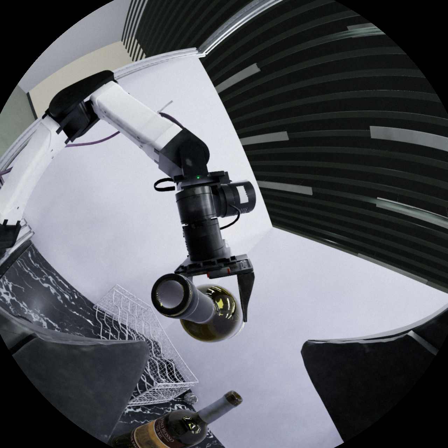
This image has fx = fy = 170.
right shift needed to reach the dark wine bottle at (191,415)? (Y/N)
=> N
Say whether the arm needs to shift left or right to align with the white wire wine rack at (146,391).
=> left
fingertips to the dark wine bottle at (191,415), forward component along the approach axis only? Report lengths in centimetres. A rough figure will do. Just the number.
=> 3
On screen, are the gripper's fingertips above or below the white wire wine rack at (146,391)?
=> above
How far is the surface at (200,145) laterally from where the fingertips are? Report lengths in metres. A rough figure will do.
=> left 0.03
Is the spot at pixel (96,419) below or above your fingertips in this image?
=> below
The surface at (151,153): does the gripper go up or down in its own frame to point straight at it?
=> up
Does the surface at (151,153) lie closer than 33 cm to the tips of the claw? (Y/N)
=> Y
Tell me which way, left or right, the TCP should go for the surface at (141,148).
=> left
